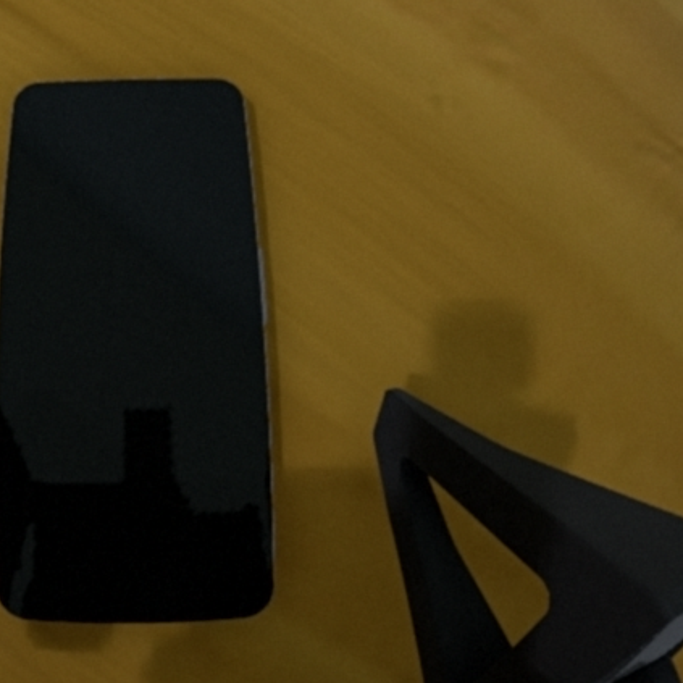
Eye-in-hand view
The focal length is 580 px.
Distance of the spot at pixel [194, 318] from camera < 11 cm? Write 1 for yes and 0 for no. 0
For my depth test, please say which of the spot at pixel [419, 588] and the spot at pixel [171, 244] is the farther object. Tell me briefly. Probably the spot at pixel [171, 244].
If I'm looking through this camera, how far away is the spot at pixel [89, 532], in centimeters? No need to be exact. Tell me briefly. It's roughly 13 cm from the lens.
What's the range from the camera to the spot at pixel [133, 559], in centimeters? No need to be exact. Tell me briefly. It's 14 cm away.
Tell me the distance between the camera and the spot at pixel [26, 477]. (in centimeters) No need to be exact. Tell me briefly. I'd estimate 13 cm.
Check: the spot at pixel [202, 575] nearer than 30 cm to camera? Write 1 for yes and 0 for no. 1
